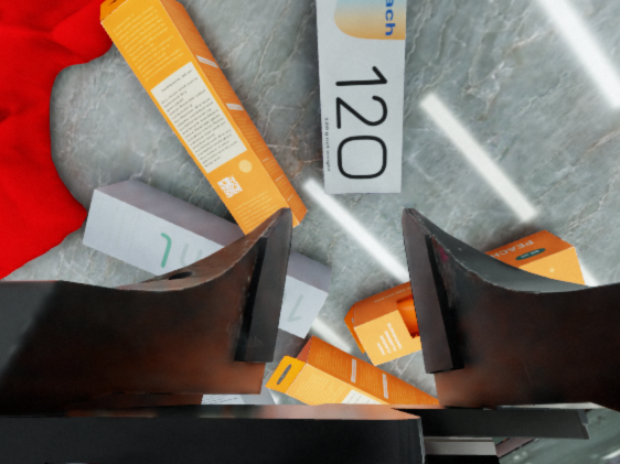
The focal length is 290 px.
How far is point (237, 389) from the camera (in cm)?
8.7
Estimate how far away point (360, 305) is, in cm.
23.8
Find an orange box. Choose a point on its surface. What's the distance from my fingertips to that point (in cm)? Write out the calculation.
Where the fingertips would meet: at (345, 202), depth ≈ 13.8 cm
Orange box: at (225, 149), depth ≈ 18.3 cm
Ahead = object depth - fingertip depth = 18.3 - 13.8 = 4.5 cm
Right of the fingertips ≈ -7.4 cm
Down from the fingertips ≈ -3.4 cm
Straight-line distance = sqrt(ahead^2 + right^2 + down^2) = sqrt(4.5^2 + (-7.4)^2 + (-3.4)^2) = 9.3 cm
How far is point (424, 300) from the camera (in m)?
0.107
